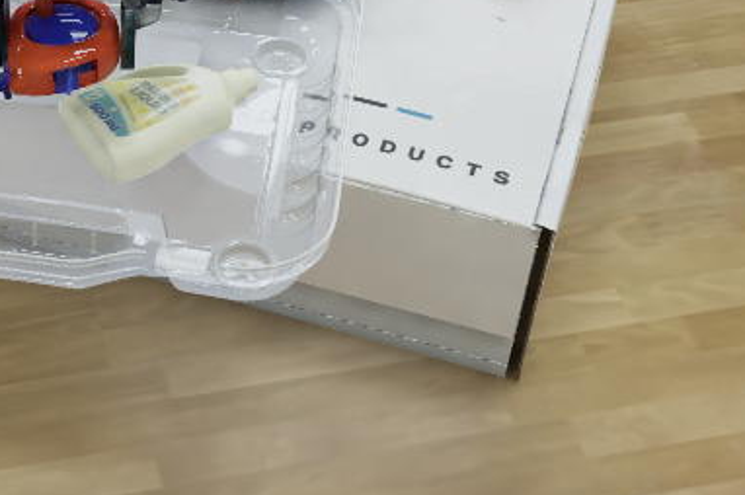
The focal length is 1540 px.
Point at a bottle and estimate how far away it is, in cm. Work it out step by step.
Location: (117, 141)
Endpoints: (80, 146), (254, 72)
Apparent size = sqrt((254 - 80)**2 + (146 - 72)**2) = 189 px
Real size ~ 9.8 cm
Distance from the camera = focal length * real size / apparent size = 1540 * 9.8 / 189 = 79.9 cm
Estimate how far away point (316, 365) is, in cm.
82.8
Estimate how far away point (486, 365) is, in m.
0.824
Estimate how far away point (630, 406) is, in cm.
81.2
